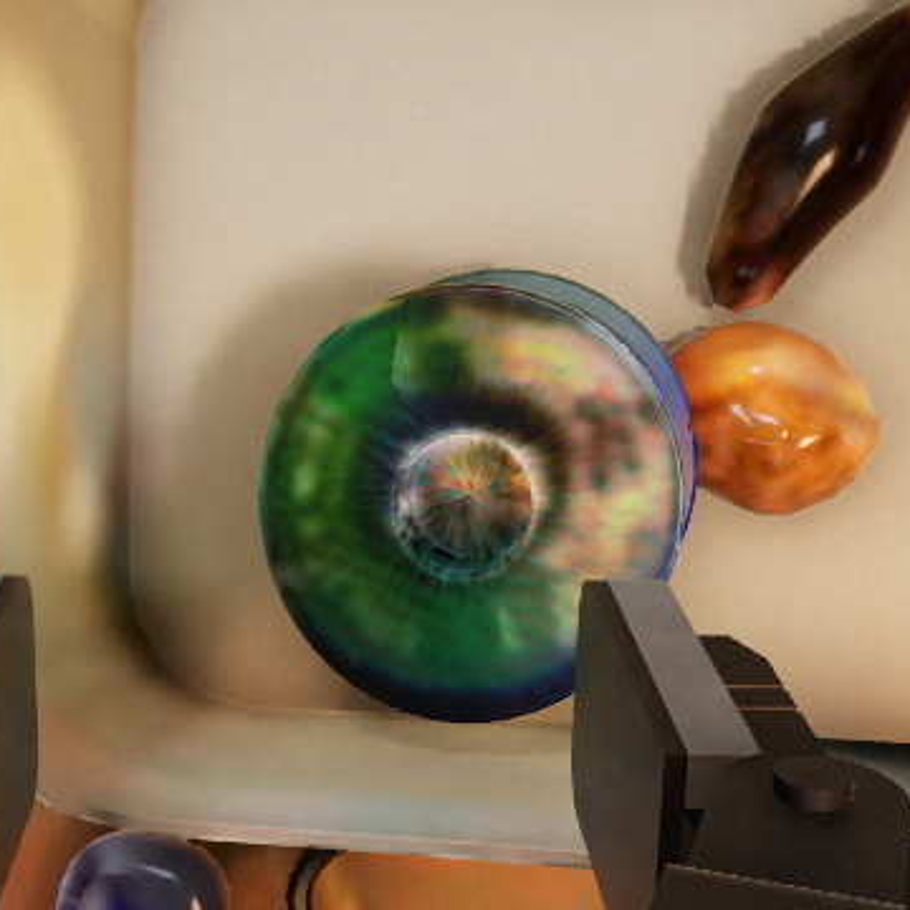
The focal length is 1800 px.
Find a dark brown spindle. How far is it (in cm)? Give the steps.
Location: (769, 213)
Opposite edges: (735, 312), (885, 12)
Span in the image = sqrt((885 - 735)^2 + (312 - 12)^2) = 335 px
Real span ≈ 4.2 cm
Distance from the camera = focal length * real span / span in the image = 1800 * 4.2 / 335 = 22.6 cm
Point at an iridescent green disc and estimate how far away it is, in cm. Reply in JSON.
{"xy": [539, 443], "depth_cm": 20.4}
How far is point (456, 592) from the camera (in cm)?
20.8
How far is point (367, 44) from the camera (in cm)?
24.5
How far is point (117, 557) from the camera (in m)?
0.245
